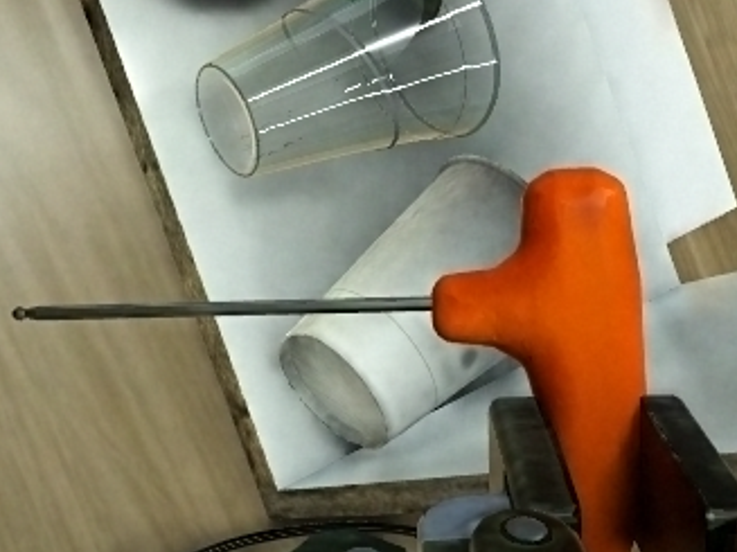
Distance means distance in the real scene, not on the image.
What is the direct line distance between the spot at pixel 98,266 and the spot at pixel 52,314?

around 28.8 centimeters

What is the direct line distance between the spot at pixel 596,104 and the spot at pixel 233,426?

around 28.9 centimeters

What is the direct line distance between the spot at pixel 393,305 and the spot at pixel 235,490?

around 31.8 centimeters

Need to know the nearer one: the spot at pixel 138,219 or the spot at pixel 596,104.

the spot at pixel 138,219

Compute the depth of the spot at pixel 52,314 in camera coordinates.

around 17.3 centimeters

